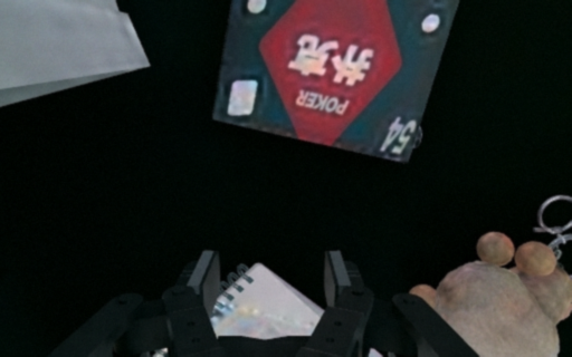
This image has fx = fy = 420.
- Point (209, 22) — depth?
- 20.4 cm
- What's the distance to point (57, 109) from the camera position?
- 21.6 cm
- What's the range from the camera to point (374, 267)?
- 24.3 cm
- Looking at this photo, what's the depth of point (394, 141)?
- 20.2 cm
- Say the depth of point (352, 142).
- 20.3 cm
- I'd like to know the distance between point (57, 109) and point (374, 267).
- 19.1 cm
